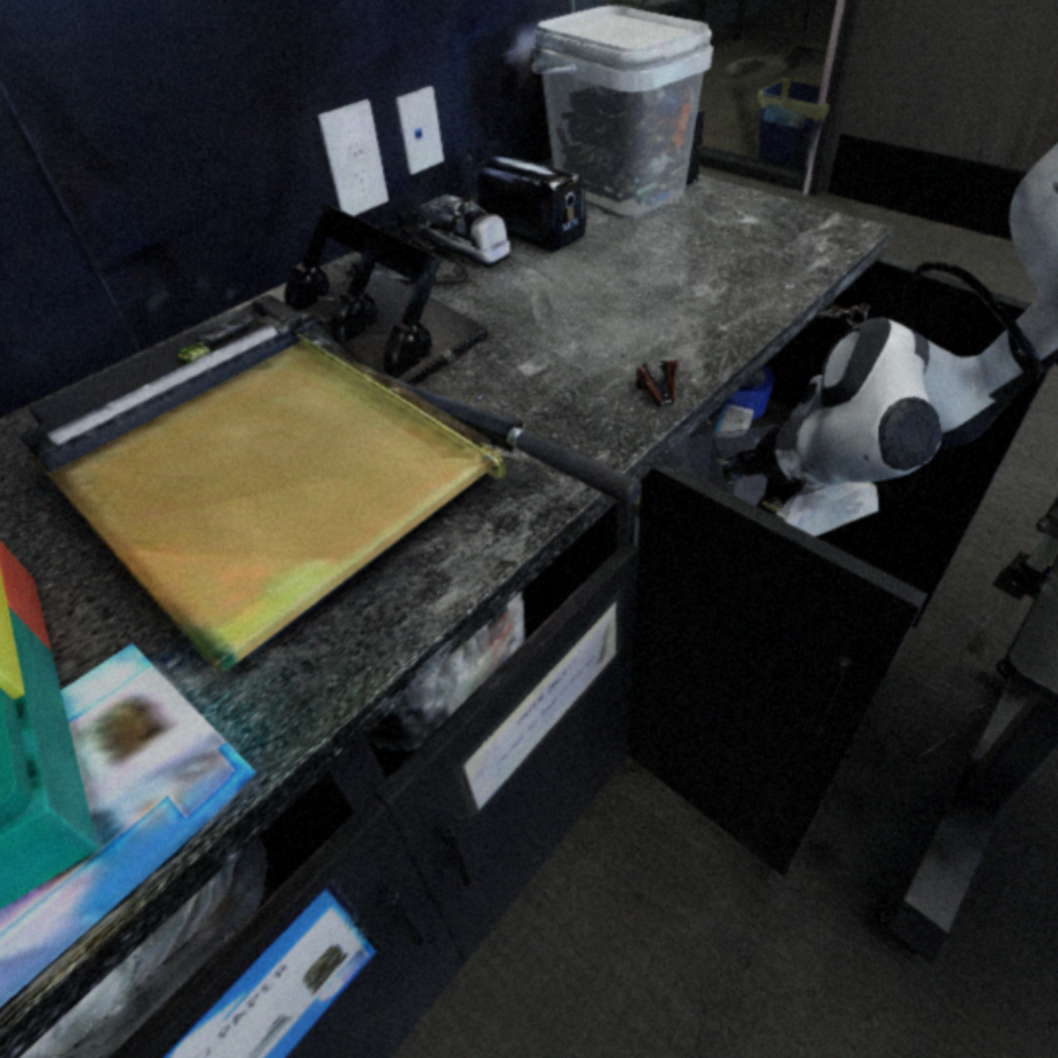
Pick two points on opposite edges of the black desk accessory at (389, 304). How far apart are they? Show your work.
Real span: about 25.8 cm
Endpoints: (303, 260), (472, 347)
Apparent span = sqrt((472 - 303)^2 + (347 - 260)^2) = 190 px
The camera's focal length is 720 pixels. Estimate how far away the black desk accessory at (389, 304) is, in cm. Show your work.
Depth = focal length * real span / apparent span = 720 * 25.8 / 190 = 97.8 cm
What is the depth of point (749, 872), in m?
1.240
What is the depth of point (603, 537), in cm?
91.1
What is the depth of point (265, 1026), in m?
0.679
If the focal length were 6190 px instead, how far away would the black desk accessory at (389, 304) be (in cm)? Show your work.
Depth = focal length * real span / apparent span = 6190 * 25.8 / 190 = 840.5 cm
